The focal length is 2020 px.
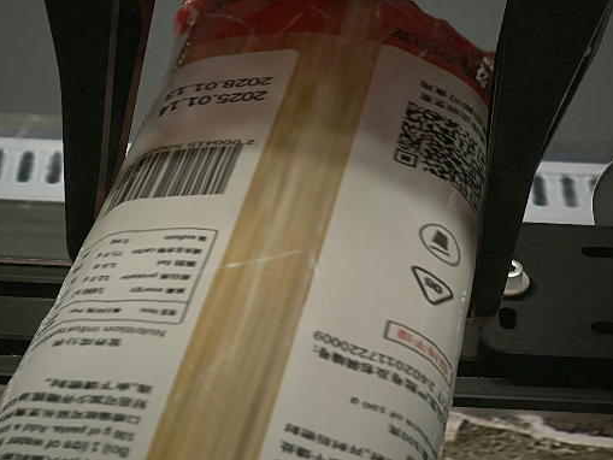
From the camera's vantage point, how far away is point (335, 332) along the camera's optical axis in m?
0.34

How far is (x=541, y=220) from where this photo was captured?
719 millimetres

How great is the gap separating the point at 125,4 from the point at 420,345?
11.3 cm

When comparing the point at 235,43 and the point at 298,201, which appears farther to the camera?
the point at 235,43

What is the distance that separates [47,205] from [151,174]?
0.35 meters

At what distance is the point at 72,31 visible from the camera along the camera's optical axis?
378 millimetres

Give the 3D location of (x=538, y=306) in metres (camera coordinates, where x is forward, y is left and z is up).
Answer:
(0.669, -0.077, -0.025)

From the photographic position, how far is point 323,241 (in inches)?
14.05

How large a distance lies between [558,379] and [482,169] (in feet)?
0.89

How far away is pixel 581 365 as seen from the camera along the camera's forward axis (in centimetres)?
65.2

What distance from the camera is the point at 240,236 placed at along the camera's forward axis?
354mm

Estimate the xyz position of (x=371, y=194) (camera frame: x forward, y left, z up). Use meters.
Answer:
(0.373, -0.012, 0.007)

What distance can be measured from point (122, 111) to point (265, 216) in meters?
0.06

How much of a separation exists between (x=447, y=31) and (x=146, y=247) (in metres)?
0.11

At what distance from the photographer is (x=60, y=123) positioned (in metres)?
0.76

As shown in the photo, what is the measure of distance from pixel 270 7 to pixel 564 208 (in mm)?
313

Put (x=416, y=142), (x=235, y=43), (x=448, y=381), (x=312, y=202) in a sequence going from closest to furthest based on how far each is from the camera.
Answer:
(x=448, y=381)
(x=312, y=202)
(x=416, y=142)
(x=235, y=43)

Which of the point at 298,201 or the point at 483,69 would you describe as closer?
the point at 298,201

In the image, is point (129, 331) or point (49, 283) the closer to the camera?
point (129, 331)

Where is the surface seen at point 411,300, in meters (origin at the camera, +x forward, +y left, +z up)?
(0.351, -0.018, -0.012)

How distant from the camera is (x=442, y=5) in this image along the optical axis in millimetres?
835

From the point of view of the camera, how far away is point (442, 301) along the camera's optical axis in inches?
14.02

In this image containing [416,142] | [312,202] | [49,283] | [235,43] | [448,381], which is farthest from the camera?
[49,283]
